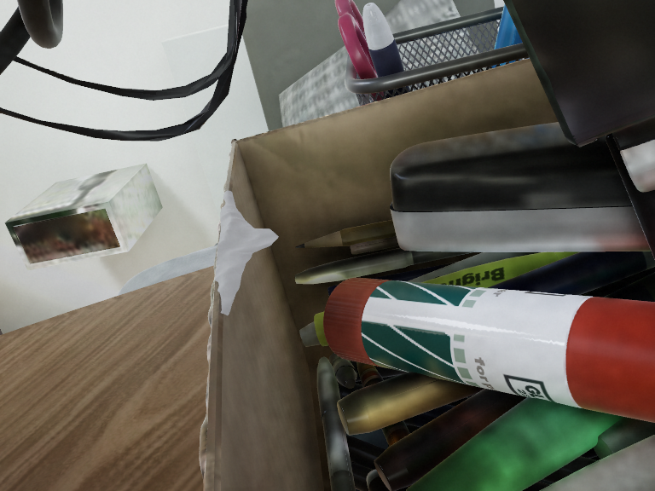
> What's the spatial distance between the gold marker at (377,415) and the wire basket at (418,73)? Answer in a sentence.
From the gold marker at (377,415) to the wire basket at (418,73) it is 14.5 centimetres.
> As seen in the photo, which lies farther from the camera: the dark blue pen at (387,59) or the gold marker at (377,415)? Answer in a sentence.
Of the dark blue pen at (387,59) and the gold marker at (377,415), the one with the larger depth is the dark blue pen.
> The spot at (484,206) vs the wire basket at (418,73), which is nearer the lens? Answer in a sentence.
Between the spot at (484,206) and the wire basket at (418,73), the one that comes first in depth is the spot at (484,206).
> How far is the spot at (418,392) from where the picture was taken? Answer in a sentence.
Looking through the camera, the spot at (418,392) is about 18.0 centimetres away.
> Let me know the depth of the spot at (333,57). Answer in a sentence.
Along the camera's viewing axis, the spot at (333,57) is 146.4 centimetres out.
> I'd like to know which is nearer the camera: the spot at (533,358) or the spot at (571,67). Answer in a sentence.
When the spot at (533,358) and the spot at (571,67) are compared by distance to the camera, the closer is the spot at (571,67).
